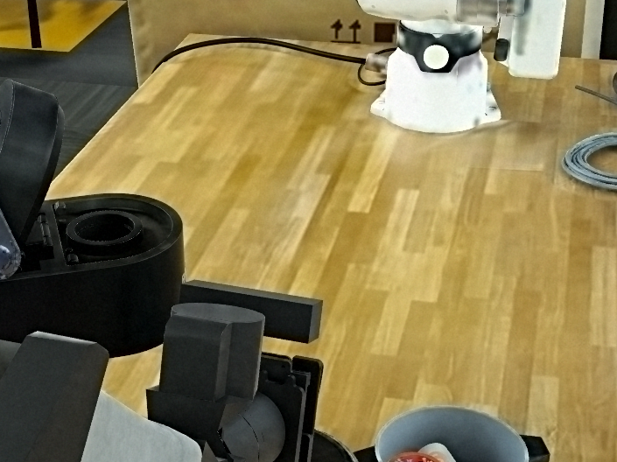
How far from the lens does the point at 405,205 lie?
5.105 ft

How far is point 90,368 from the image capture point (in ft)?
1.520

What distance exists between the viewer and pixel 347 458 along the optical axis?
94.2cm

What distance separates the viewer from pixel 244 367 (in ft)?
2.373

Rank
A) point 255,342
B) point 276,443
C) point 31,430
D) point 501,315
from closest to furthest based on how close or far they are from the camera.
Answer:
point 31,430, point 255,342, point 276,443, point 501,315

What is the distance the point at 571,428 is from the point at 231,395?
0.521 m

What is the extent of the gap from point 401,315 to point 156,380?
0.920 ft

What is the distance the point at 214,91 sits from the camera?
190.9 centimetres

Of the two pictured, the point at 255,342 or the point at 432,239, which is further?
the point at 432,239

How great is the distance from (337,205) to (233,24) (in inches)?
29.77

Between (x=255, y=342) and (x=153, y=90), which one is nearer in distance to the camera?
(x=255, y=342)

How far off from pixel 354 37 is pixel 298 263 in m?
0.867

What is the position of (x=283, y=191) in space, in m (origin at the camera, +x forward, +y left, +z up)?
(1.592, 0.033, 0.052)

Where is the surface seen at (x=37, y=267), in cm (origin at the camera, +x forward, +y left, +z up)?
(85.0, 19.0, -2.5)

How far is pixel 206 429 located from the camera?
0.702 m

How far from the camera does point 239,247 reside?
1456 millimetres

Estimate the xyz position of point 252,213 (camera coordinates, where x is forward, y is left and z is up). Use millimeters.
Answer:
(1536, 70, 23)

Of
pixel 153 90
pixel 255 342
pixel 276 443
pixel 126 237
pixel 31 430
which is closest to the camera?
pixel 31 430

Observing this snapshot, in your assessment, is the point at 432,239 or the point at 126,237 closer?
the point at 126,237

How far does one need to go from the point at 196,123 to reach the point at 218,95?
0.114m

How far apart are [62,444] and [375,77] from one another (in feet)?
5.109

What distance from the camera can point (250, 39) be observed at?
6.814 ft

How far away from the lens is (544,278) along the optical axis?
1.392 metres
